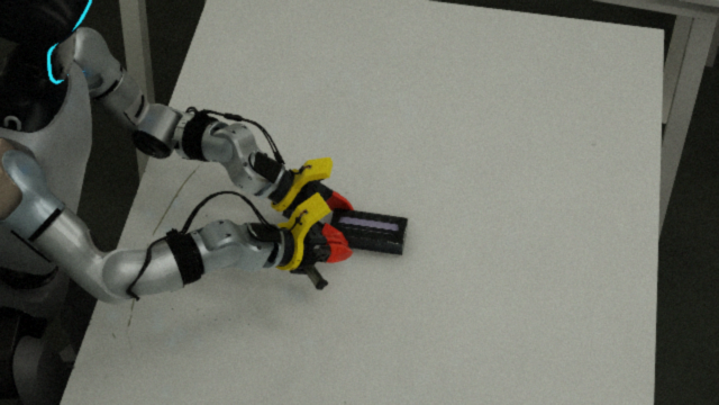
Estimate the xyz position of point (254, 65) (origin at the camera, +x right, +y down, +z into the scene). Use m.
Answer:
(-0.175, -0.227, 2.472)

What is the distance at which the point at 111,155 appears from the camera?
11.201 ft

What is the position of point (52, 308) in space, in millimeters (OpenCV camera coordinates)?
(-462, 160, 2236)

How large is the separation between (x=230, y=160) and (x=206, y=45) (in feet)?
1.379

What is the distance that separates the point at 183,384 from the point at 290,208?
306 mm

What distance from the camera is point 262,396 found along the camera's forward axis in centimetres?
201.6

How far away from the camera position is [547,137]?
93.49 inches

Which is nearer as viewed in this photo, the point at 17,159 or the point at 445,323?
the point at 17,159

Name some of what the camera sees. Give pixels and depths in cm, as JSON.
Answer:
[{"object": "black rectangular box", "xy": [360, 225], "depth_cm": 220.0}]

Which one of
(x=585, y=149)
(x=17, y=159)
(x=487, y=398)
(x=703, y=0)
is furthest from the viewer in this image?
(x=703, y=0)

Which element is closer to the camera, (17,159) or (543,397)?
(17,159)

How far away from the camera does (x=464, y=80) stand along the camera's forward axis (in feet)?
8.077

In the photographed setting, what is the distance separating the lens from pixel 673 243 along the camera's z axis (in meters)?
3.252

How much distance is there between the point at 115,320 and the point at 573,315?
652 millimetres

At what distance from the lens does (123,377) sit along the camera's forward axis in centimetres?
203.1

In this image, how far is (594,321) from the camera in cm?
212.2

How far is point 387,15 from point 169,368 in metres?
0.822

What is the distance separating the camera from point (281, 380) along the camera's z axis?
6.677ft
